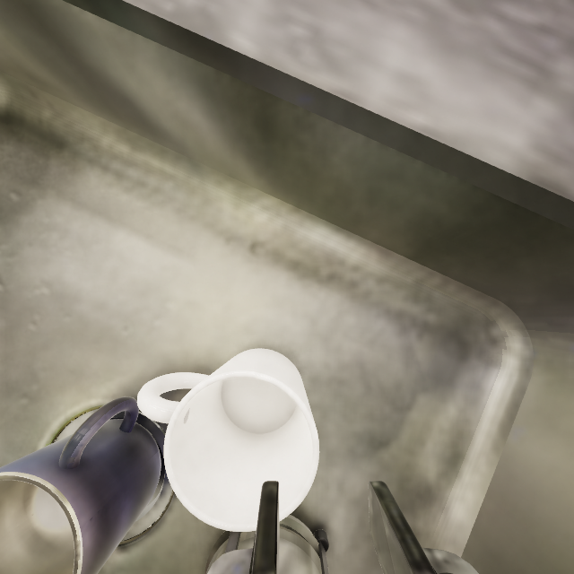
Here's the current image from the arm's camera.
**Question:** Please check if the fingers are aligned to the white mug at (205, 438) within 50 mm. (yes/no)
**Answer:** No

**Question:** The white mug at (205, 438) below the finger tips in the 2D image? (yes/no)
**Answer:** No

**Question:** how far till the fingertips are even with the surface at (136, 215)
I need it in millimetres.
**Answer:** 119

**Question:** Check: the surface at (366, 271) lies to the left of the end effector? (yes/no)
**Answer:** No

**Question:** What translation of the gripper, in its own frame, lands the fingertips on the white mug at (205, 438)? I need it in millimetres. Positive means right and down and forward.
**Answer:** -69, 12, 72

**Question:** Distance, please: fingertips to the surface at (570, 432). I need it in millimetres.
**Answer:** 168

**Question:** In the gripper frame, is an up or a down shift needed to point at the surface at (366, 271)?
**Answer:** up

